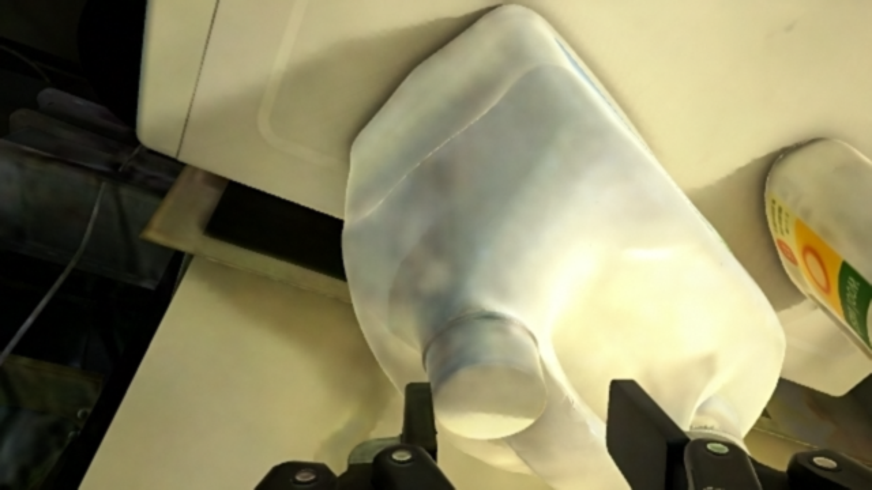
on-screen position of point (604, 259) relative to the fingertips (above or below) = Above.
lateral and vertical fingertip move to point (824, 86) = Right: 0.249 m; up: 0.110 m.
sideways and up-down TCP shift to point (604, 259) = Right: 0.042 m; up: 0.031 m.
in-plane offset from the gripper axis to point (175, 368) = Left: 0.192 m; down: 0.080 m.
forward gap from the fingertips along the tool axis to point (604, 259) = 0.057 m.
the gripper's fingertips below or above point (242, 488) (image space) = Above.
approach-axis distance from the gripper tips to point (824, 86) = 0.242 m.
